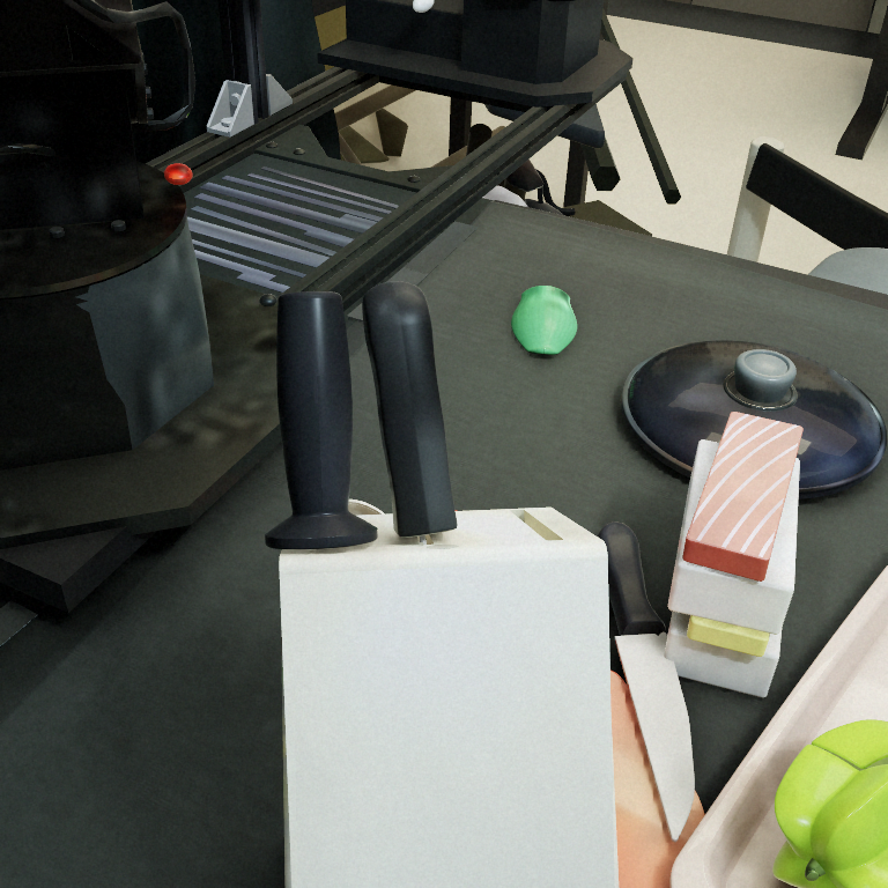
Prompt: Tell me: the toy food slice at [747, 636] or the toy sharpening steel at [324, 386], which is nearer the camera?
1. the toy sharpening steel 2. the toy food slice
Response: 1.

Prompt: What's the overall length of the toy kitchen knife at [414, 367]?
1. 11.3 cm 2. 5.5 cm
Response: 2.

Prompt: How far should the jaws open to grab the toy kitchen knife at [414, 367]?
Response: 1.4 cm.

Prompt: How far apart are the toy paring knife at [674, 729] and the green vegetable at [553, 320] in real space, point to point?
1. 25.4 cm 2. 38.1 cm
Response: 1.

Prompt: Nearer to camera: the toy kitchen knife at [414, 367], or the green vegetable at [553, 320]?
1. the green vegetable 2. the toy kitchen knife
Response: 2.

